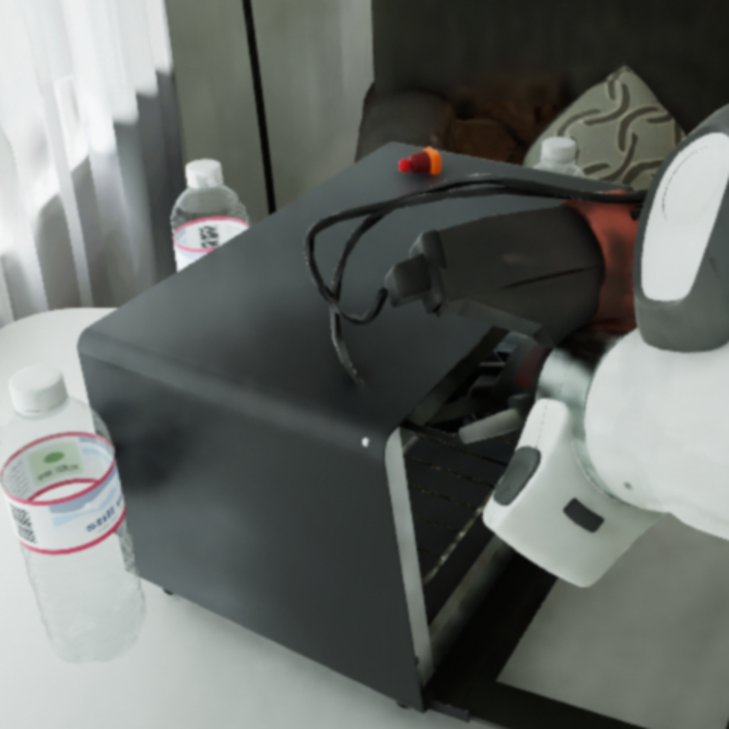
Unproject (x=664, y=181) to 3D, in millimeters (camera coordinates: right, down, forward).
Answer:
(123, -75, 398)

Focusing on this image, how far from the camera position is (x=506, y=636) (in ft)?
1.88

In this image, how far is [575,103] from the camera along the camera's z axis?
1736 millimetres

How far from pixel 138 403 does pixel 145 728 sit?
0.19 metres

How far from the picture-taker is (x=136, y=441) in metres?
0.56

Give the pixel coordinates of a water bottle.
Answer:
(68,524)

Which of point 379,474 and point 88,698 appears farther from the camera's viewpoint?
point 88,698

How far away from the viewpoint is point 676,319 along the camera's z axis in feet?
1.22

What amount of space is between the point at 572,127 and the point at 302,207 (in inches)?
44.57

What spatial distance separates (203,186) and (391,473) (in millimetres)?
380

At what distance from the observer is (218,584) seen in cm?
58.5

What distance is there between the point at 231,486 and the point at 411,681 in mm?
143

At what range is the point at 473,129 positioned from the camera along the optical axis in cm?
181.8

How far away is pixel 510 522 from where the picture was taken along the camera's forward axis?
0.45 m

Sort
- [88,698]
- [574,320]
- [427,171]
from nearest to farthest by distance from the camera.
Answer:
[574,320], [88,698], [427,171]

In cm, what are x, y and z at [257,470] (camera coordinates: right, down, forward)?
(-5.6, 5.5, 51.0)

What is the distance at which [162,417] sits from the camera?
53.3cm

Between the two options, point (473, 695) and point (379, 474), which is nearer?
point (379, 474)
